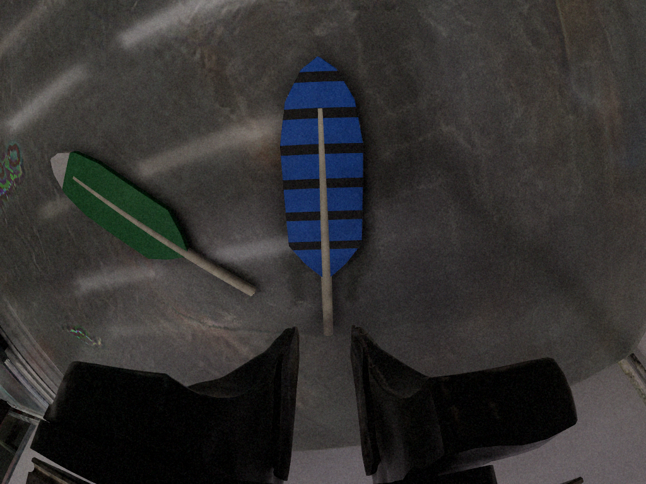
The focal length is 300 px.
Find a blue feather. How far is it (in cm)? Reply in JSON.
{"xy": [330, 150], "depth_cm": 11.3}
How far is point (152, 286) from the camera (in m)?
0.150
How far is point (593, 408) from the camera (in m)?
0.207
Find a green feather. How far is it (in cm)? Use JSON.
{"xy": [156, 222], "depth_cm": 12.7}
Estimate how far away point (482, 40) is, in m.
0.093
